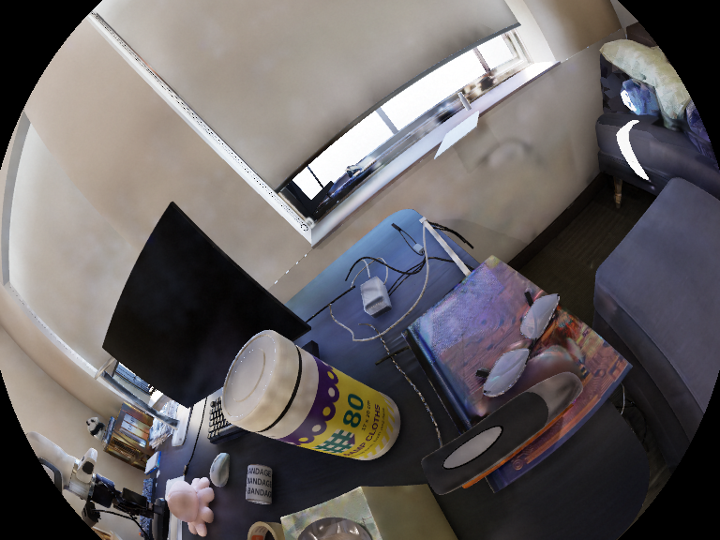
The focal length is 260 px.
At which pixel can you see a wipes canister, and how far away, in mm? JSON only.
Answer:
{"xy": [291, 394], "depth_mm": 198}

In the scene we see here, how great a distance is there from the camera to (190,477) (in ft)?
1.58

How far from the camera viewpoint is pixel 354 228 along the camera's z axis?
81.9 centimetres

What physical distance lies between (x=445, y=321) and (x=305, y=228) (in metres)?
0.68

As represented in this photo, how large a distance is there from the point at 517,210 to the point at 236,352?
1101mm

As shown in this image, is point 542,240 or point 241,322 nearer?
point 241,322

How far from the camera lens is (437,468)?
0.437ft

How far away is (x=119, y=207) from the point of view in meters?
0.60

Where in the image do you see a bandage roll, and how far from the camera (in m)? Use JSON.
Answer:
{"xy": [255, 493], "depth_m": 0.299}

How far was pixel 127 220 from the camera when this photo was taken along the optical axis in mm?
629

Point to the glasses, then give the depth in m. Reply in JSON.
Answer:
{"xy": [509, 366], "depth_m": 0.204}

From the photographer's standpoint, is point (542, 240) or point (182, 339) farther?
point (542, 240)

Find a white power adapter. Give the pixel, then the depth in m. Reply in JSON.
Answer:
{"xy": [377, 297], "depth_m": 0.458}

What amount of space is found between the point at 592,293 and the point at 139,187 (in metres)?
1.74

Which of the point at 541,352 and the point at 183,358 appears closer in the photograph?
the point at 541,352

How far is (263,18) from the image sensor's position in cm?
46.2

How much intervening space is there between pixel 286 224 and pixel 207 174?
29.8 cm

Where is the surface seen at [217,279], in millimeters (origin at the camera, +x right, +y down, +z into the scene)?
(-225, 15, 362)

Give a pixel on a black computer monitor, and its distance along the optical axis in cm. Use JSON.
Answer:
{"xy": [184, 311], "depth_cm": 38.6}

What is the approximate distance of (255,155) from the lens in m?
0.69

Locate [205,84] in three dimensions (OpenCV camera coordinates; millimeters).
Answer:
(-466, -559, 535)

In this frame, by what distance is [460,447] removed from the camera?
5.32 inches
